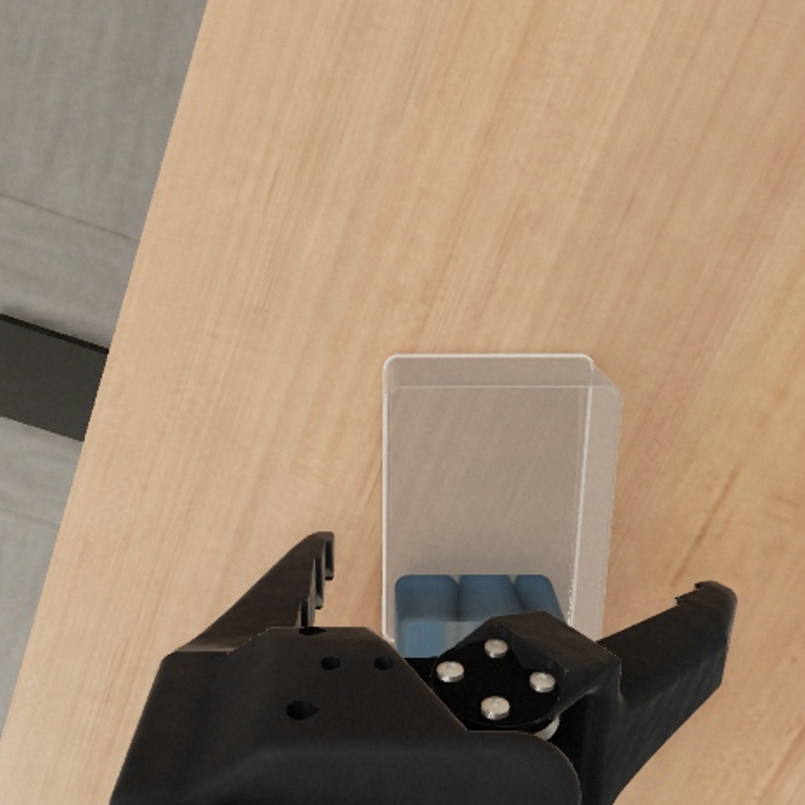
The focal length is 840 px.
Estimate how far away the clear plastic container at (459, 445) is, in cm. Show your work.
Actual size ~ 6.1 cm
Edge pixels: (383, 500), (612, 500)
Apparent size = 612 - 383 = 229 px
Distance = focal length * actual size / apparent size = 840 * 6.1 / 229 = 22.4 cm
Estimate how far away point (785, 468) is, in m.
0.23
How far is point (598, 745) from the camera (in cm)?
13.6
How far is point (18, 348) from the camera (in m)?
0.97
